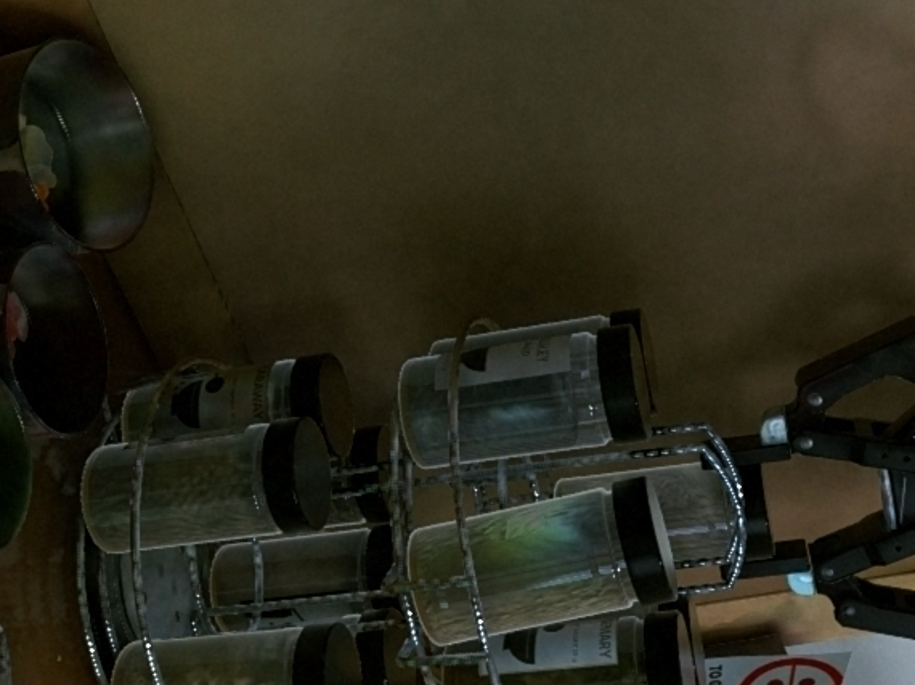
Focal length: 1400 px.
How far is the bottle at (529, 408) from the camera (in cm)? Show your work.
Physical size ≈ 4.2 cm
Endpoints: (521, 341), (535, 453)
Apparent size = √((535 − 521)² + (453 − 341)²) = 113 px
Distance = focal length × physical size ÷ apparent size = 1400 × 4.2 ÷ 113 = 52.0 cm
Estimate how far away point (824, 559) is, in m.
0.59
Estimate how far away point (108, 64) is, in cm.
55.8
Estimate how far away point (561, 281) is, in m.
0.62
